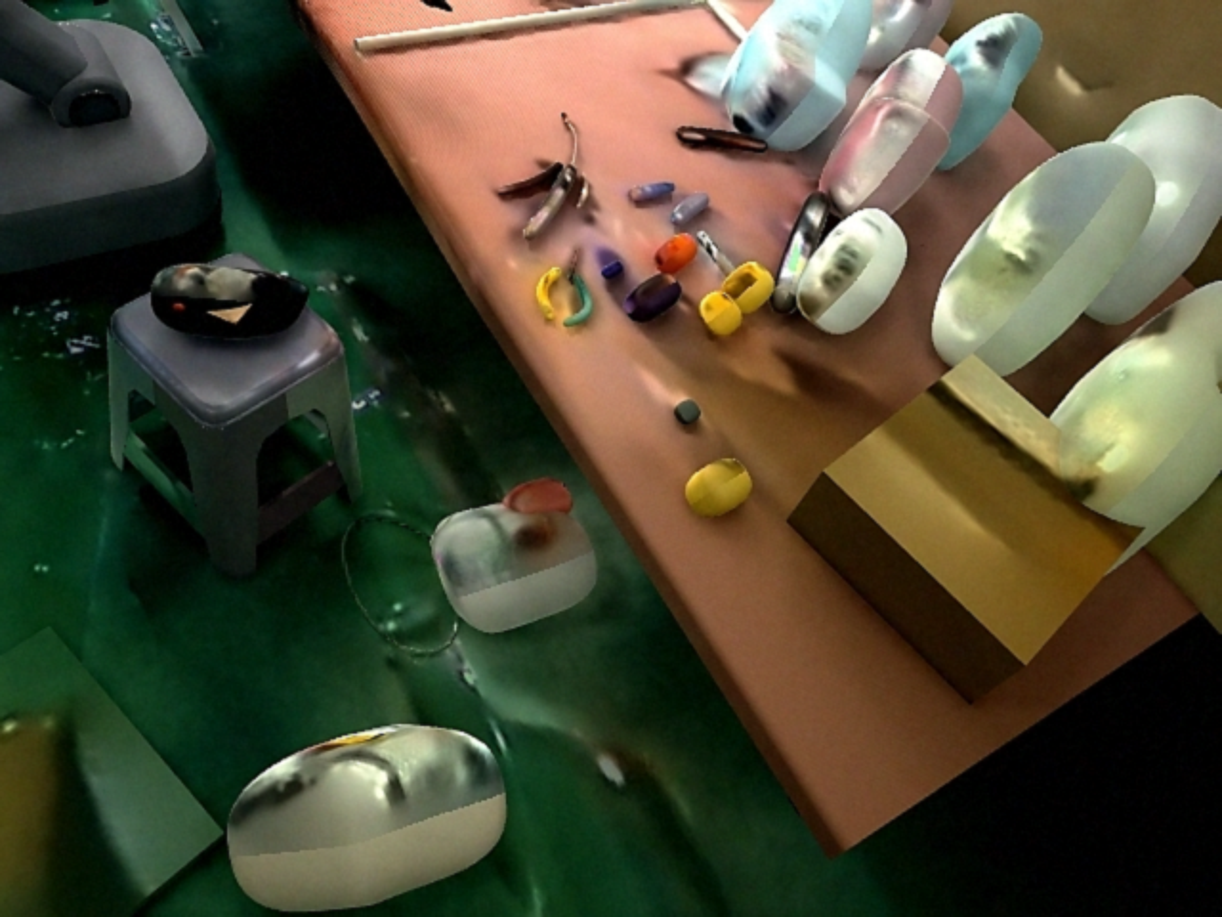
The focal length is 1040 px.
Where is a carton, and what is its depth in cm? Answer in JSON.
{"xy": [974, 461], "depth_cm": 150.1}
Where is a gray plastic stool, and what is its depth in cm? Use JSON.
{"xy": [182, 373], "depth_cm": 168.8}
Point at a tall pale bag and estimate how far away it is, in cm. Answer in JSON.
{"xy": [1054, 207], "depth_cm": 166.6}
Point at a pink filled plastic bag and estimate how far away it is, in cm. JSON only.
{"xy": [890, 115], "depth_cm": 181.5}
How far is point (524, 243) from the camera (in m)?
1.72
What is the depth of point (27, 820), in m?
1.65
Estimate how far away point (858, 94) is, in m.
2.21
